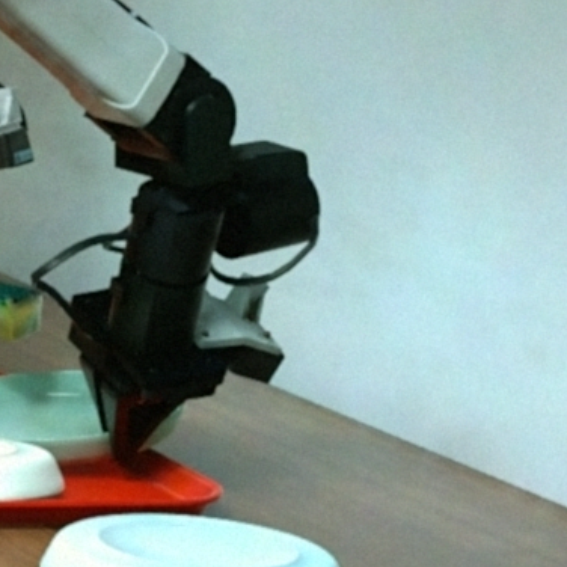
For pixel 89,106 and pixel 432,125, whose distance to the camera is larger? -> pixel 432,125
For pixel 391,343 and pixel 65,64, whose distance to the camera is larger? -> pixel 391,343
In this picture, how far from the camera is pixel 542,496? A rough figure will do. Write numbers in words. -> two hundred fifty-five centimetres
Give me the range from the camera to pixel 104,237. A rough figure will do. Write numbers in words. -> two hundred thirty-two centimetres
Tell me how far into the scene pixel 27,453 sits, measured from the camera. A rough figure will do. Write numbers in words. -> two hundred thirty-four centimetres
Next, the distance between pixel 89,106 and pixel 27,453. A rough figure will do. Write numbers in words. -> twenty-three centimetres
